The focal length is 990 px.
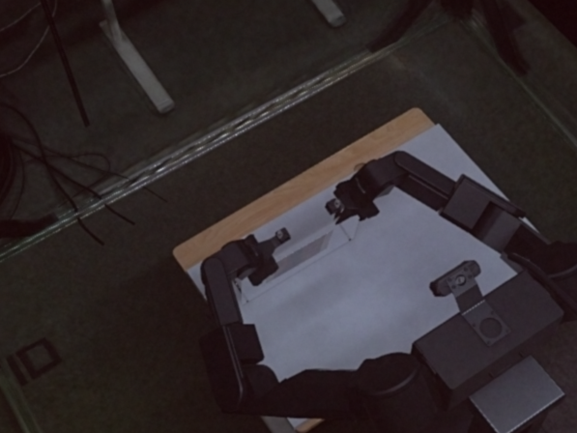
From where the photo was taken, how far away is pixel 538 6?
11.764 feet

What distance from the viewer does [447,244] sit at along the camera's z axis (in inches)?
100.75

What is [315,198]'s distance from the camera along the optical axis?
8.684 ft

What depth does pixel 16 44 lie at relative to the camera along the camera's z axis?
3.734 metres

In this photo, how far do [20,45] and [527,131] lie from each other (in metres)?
1.888

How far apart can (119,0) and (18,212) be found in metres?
0.972

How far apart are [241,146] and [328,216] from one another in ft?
3.043

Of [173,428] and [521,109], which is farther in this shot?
[521,109]

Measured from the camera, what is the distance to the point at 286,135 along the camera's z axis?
3483 mm

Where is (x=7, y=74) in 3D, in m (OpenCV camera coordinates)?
(-1.036, -0.521, 3.659)

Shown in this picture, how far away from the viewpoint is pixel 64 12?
12.533ft

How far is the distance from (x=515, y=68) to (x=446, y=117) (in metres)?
0.313

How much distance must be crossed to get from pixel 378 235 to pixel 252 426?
0.763 m

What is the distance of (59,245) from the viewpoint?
3295 millimetres

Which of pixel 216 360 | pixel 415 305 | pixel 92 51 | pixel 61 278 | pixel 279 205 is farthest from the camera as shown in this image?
pixel 92 51

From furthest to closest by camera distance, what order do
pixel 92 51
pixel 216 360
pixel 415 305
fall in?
pixel 92 51
pixel 415 305
pixel 216 360

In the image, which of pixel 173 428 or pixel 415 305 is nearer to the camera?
pixel 415 305

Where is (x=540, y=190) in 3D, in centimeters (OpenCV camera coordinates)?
(84.4, -8.6, 332.3)

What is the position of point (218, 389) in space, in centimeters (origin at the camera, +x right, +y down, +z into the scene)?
(-13.9, 34.7, 198.7)

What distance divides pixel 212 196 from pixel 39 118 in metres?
0.727

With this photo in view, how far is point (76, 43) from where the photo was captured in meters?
3.740

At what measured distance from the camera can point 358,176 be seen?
7.295 ft
